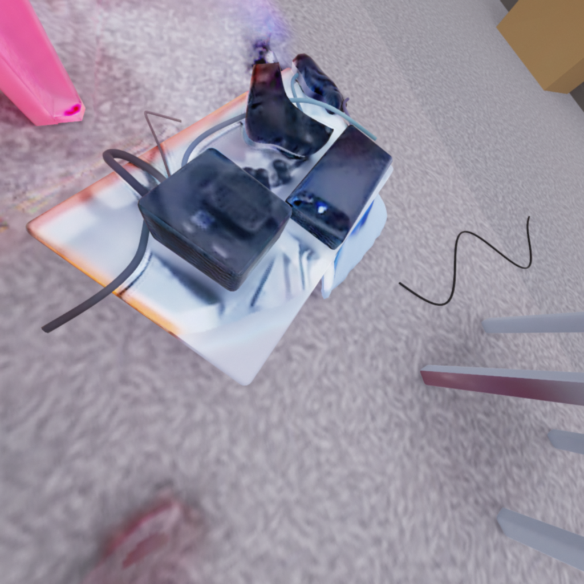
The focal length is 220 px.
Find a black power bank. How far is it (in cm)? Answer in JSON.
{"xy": [341, 171], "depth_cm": 22.1}
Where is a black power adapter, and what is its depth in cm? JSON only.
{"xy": [220, 244], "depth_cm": 13.5}
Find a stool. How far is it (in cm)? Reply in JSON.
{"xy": [563, 387], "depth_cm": 27.1}
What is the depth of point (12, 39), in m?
0.29
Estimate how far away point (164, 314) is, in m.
0.16
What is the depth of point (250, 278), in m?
0.19
